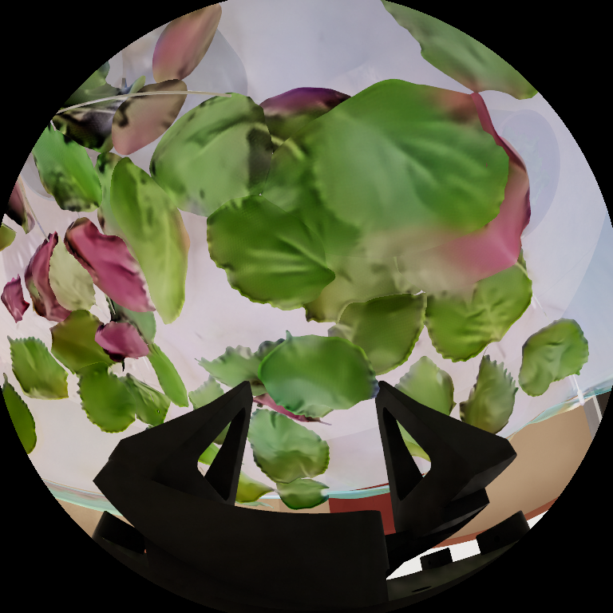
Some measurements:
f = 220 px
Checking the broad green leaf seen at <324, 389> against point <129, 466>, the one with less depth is point <129, 466>.
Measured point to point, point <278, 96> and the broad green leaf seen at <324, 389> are 14.1 centimeters apart.
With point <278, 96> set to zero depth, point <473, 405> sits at 3.3 centimeters.
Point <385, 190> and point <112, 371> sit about 26.1 centimeters from each other.
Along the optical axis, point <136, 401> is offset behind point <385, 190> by 11.4 centimeters.
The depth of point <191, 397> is 15.8 centimeters.
